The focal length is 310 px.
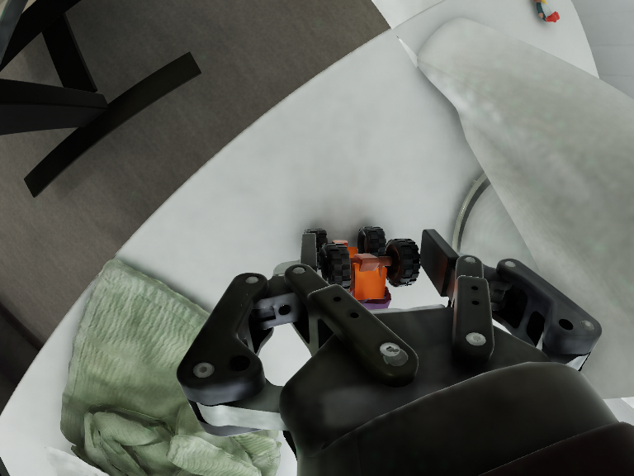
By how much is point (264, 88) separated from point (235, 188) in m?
0.768

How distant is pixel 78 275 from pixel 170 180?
487 millimetres

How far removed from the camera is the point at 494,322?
1.010ft

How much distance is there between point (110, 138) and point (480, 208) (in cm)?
95.5

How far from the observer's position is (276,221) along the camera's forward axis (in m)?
0.204

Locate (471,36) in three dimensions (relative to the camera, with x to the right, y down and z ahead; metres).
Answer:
(0.106, -0.138, 0.164)

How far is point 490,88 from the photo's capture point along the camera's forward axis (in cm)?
14.5

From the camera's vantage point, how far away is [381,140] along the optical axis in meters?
0.204

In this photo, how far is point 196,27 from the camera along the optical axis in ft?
2.345

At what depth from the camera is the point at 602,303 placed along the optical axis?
0.099 m

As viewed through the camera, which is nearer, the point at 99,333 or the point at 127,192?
the point at 99,333

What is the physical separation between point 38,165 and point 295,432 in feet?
3.287

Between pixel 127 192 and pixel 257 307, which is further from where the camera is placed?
pixel 127 192

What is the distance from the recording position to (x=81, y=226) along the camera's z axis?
806 millimetres

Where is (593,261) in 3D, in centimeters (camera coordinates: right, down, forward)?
(13.4, 1.1, 10.8)

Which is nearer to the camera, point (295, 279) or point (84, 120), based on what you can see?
point (295, 279)

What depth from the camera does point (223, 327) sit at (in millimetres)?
91
